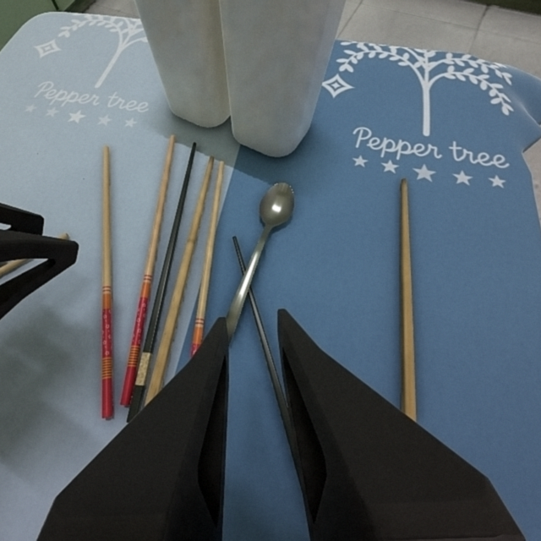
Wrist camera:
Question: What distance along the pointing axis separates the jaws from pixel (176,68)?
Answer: approximately 0.200 metres

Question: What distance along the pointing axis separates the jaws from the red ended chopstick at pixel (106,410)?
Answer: approximately 0.014 metres

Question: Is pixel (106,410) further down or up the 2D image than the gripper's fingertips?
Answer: down

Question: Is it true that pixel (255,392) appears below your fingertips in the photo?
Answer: yes

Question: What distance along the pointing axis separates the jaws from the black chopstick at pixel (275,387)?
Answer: approximately 0.022 metres

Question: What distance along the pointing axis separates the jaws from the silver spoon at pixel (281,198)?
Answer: approximately 0.144 metres

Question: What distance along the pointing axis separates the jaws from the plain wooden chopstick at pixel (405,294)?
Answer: approximately 0.070 metres

